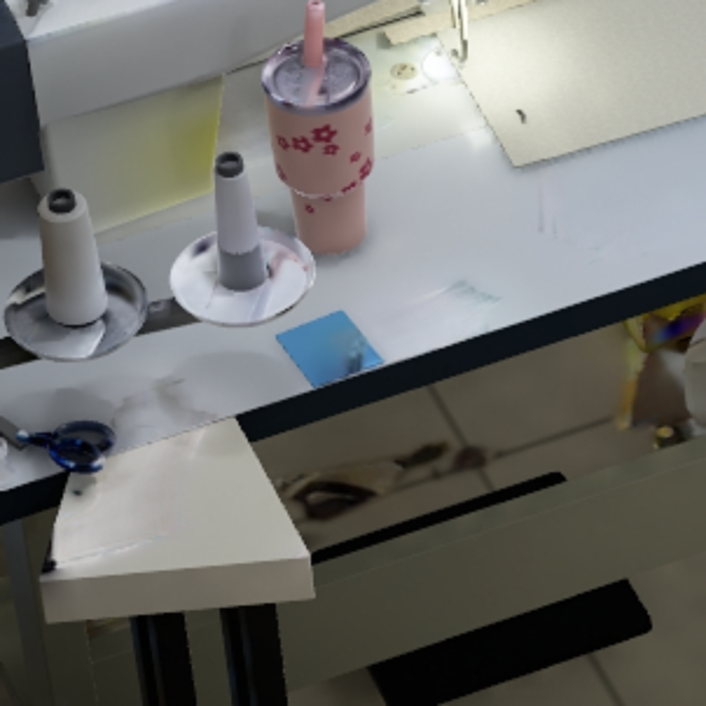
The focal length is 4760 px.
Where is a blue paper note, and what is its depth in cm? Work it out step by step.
Location: (321, 361)
Endpoints: (294, 362), (364, 335)
Size in pixels = √((364 - 294)² + (362 - 335)²) = 75 px
Actual size ≈ 6.6 cm
Depth = focal length · actual size / size in pixels = 4760 · 6.6 / 75 = 418.9 cm
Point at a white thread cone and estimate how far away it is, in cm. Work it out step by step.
Location: (71, 267)
Endpoints: (42, 262), (97, 255)
Size in pixels = √((97 - 42)² + (262 - 255)²) = 55 px
Actual size ≈ 4.5 cm
Depth = focal length · actual size / size in pixels = 4760 · 4.5 / 55 = 389.5 cm
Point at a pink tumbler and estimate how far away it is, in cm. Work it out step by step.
Location: (323, 197)
Endpoints: (280, 177), (373, 167)
Size in pixels = √((373 - 280)² + (177 - 167)²) = 94 px
Actual size ≈ 8.1 cm
Depth = focal length · actual size / size in pixels = 4760 · 8.1 / 94 = 410.2 cm
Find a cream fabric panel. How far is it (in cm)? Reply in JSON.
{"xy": [566, 90], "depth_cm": 431.1}
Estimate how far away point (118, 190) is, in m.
4.193
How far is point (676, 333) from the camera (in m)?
5.125
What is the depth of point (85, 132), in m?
4.143
